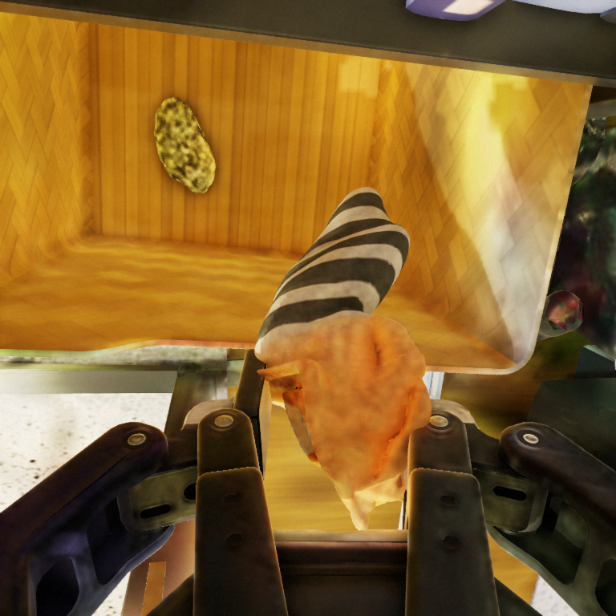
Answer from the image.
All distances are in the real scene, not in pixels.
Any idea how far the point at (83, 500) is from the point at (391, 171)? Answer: about 450 millimeters
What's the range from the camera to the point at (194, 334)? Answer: about 259 millimeters
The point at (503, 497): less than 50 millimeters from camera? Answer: no
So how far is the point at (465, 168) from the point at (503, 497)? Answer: about 278 millimeters
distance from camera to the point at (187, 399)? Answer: about 1149 millimeters
